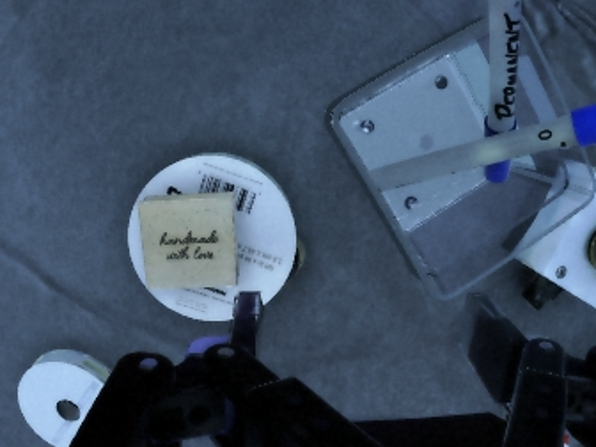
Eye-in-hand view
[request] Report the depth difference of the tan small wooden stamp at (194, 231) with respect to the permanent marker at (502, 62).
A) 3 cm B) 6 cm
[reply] B
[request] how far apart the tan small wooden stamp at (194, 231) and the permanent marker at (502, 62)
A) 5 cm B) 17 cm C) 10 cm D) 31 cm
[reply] B
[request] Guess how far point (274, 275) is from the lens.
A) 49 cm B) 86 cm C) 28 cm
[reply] C
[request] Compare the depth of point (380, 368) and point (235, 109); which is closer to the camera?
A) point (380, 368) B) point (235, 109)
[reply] B
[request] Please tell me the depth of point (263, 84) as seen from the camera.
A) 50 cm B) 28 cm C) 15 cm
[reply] B
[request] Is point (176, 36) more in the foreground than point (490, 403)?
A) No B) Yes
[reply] B
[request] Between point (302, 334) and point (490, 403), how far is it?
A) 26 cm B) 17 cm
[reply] B
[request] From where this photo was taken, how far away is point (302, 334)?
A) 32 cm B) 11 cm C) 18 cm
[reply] A
